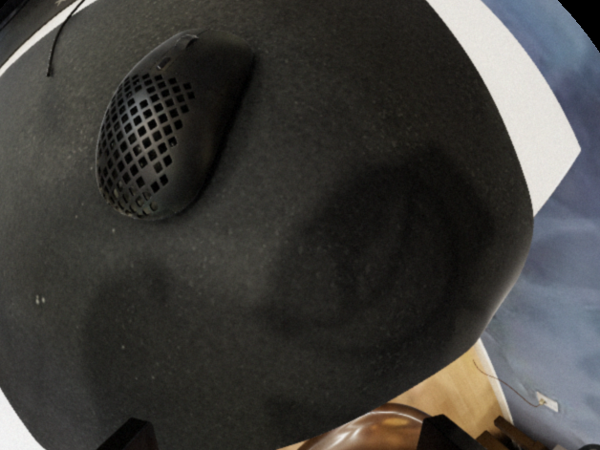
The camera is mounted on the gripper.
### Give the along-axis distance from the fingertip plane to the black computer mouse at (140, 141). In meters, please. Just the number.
0.007

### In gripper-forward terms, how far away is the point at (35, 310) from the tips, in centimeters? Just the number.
4.4

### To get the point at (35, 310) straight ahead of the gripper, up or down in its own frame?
up

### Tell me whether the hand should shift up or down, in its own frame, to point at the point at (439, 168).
up

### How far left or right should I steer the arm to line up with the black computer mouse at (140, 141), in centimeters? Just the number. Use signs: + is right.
-6.1

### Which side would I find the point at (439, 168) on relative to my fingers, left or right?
right

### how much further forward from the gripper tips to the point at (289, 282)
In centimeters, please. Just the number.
4.6

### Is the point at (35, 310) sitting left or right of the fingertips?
left

